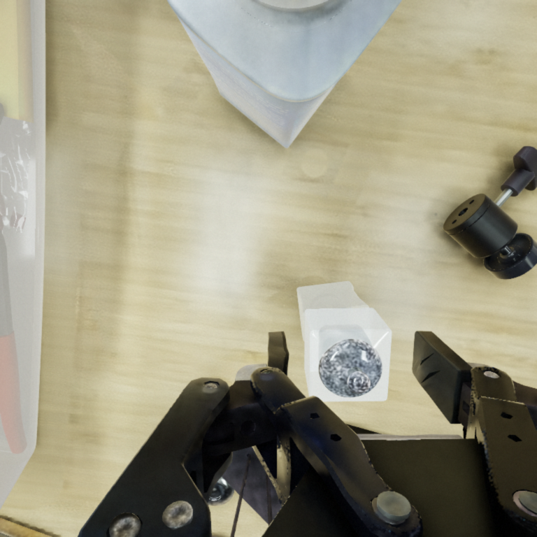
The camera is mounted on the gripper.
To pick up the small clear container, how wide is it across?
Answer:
Approximately 4.1 centimeters.
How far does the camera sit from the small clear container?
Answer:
Around 15.9 centimeters.
